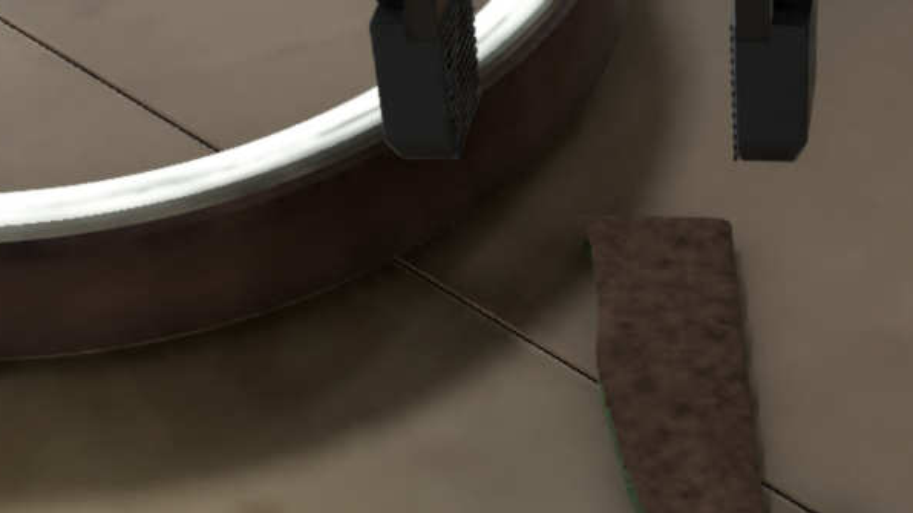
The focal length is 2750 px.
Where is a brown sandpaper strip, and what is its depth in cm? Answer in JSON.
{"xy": [677, 406], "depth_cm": 34.0}
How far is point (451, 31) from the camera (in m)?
0.317
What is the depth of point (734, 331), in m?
0.352
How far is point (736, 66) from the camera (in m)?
0.312
